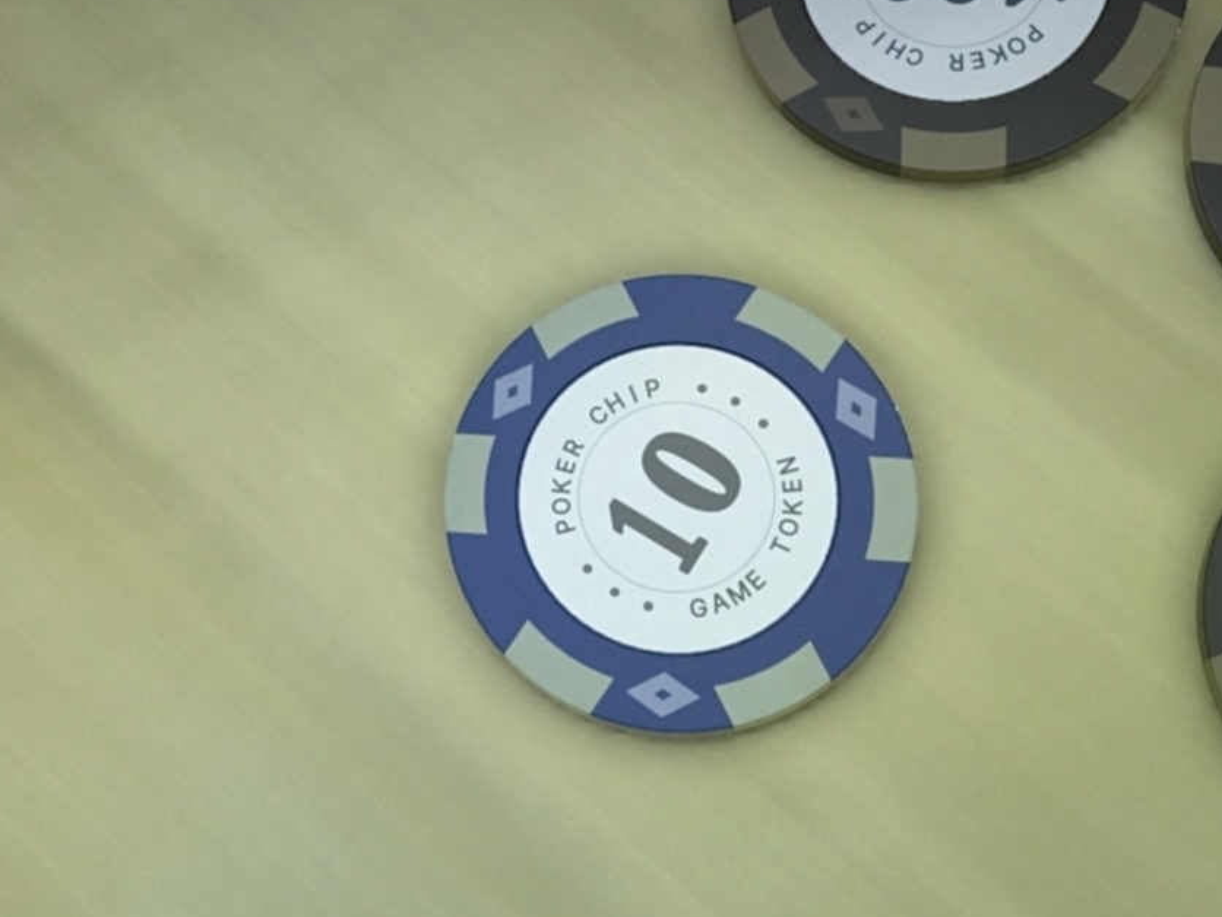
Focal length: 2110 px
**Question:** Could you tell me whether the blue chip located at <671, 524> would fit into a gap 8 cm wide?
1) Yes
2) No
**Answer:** 1

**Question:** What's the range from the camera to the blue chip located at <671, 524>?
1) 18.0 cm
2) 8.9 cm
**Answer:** 1

